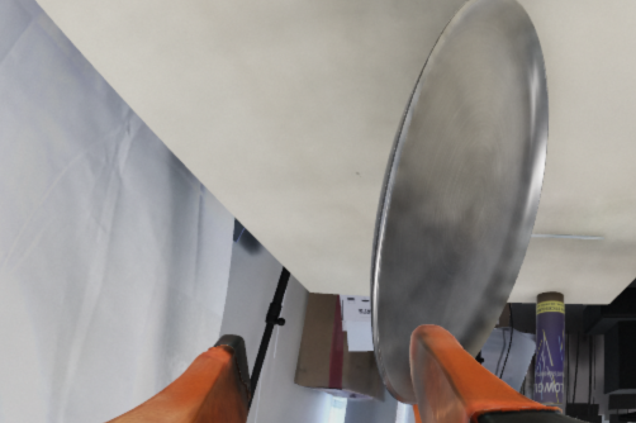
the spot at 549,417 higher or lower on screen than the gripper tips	lower
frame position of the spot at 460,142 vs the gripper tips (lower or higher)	higher
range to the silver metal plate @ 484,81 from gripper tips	7.4 inches
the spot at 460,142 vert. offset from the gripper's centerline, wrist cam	up by 2.0 inches
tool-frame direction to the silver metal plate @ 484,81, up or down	up
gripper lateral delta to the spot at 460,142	right by 2.8 inches
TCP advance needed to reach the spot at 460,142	4.7 inches
